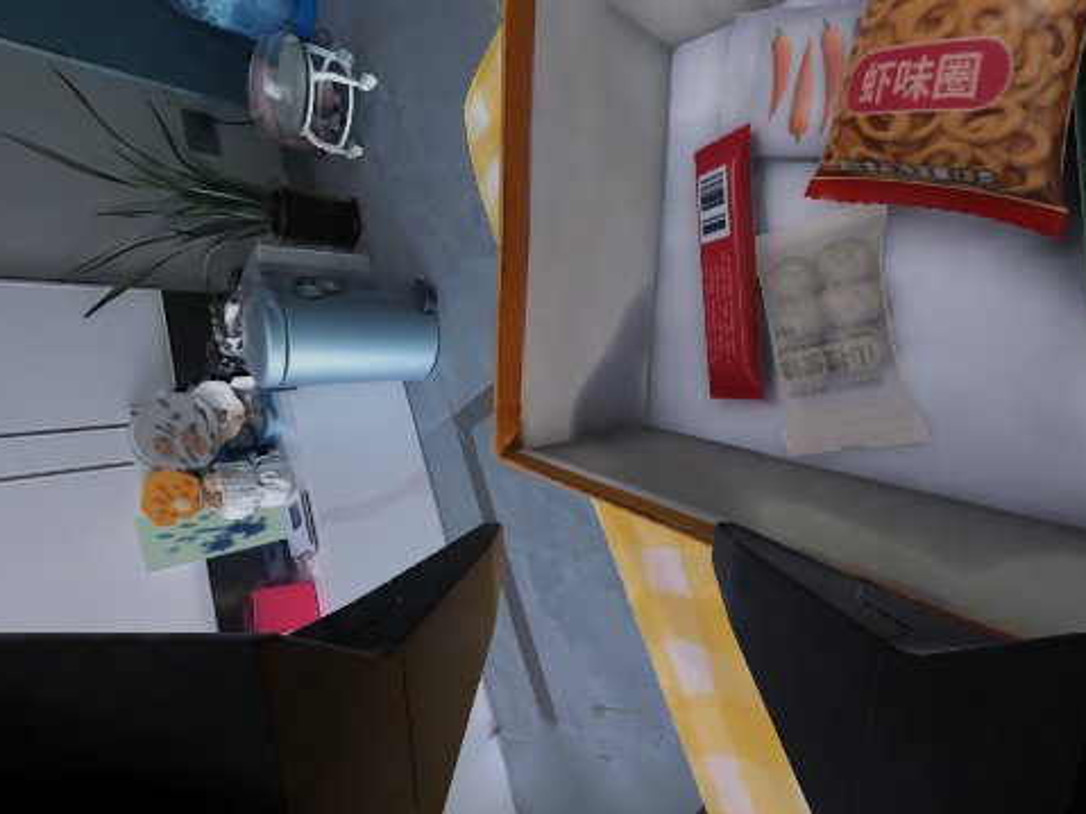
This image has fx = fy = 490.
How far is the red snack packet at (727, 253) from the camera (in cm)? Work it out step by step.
True size: about 12.1 cm
Edge pixels: (721, 138), (735, 399)
Size in pixels = sqrt((735 - 721)^2 + (399 - 138)^2) = 261 px
Distance = focal length * true size / size in pixels = 490 * 12.1 / 261 = 22.7 cm
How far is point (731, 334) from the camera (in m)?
0.230
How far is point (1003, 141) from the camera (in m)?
0.131
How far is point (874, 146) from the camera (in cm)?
15.7
